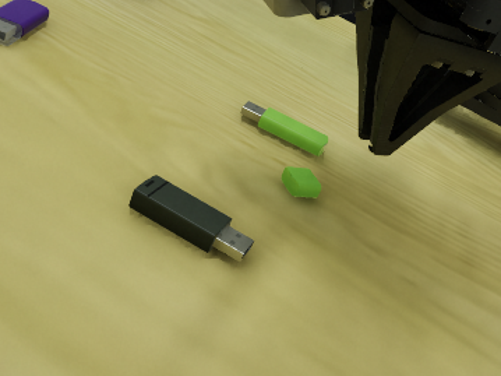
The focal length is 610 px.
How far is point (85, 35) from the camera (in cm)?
36.1
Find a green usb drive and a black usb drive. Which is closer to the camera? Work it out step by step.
Green usb drive: at (257, 112), depth ≈ 35.1 cm
Black usb drive: at (145, 199), depth ≈ 23.9 cm
Comparison: 23.9 < 35.1
Answer: black usb drive
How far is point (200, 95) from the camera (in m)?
0.357
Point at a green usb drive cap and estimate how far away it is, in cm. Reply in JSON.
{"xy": [304, 188], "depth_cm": 30.2}
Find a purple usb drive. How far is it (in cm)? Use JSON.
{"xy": [18, 10], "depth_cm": 33.2}
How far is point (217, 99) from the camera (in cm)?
36.1
